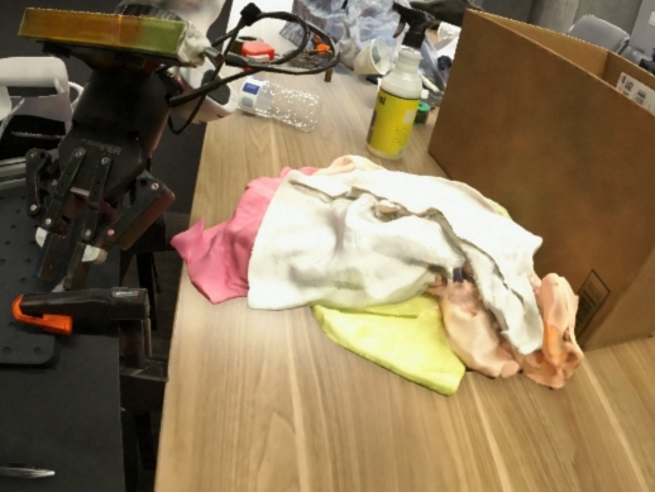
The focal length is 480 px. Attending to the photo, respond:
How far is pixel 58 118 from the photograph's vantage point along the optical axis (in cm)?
45.4

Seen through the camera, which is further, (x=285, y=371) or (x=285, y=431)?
(x=285, y=371)

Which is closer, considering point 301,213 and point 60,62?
point 301,213

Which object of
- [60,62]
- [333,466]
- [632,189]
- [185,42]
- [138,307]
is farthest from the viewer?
[60,62]

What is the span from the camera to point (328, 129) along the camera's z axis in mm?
819

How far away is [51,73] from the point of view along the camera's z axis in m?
0.482

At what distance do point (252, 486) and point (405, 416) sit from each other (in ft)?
0.473

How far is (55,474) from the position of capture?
23.7cm

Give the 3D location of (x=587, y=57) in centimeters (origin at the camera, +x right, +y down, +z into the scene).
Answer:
(50.5, -35.1, 77.1)

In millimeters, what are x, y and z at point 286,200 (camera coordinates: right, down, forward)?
(-41, -46, 479)

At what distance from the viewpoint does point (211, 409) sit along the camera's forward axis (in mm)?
356

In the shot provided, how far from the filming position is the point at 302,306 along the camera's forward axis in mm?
450

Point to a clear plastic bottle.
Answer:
[301,105]

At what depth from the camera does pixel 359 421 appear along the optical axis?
14.79 inches

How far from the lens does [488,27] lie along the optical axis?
621mm

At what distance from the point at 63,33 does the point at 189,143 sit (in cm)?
194.0

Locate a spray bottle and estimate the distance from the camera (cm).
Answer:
(391, 135), 73.1 cm

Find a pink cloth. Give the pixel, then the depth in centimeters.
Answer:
(219, 249), 47.2 centimeters

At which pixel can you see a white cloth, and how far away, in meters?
(349, 242), 0.424 meters

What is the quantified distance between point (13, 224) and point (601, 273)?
1.974ft

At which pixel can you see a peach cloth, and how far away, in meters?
[484, 342], 0.422 meters

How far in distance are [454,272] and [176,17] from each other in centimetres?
33.0

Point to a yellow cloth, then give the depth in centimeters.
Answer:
(402,345), 43.8 centimeters
